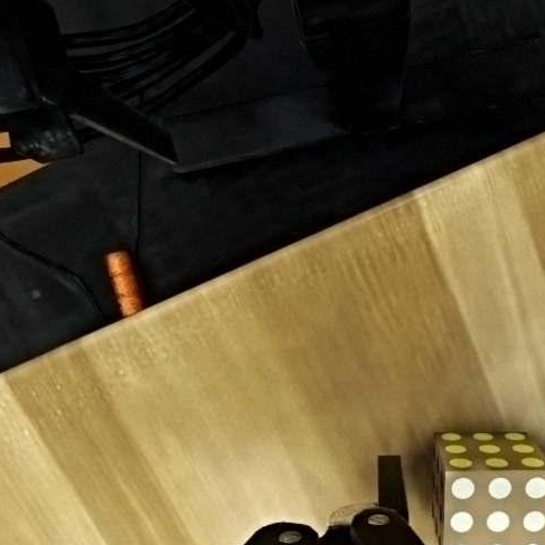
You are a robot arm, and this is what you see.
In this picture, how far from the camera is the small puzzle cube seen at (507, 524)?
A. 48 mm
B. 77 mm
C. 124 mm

C

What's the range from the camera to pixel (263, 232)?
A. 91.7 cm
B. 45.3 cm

A

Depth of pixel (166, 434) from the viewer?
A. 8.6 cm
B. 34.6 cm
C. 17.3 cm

C

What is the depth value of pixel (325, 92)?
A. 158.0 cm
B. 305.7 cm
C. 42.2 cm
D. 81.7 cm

D

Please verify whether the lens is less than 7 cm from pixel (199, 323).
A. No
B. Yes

A

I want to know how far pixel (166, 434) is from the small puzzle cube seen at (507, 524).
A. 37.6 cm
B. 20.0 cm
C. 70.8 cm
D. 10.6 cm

D

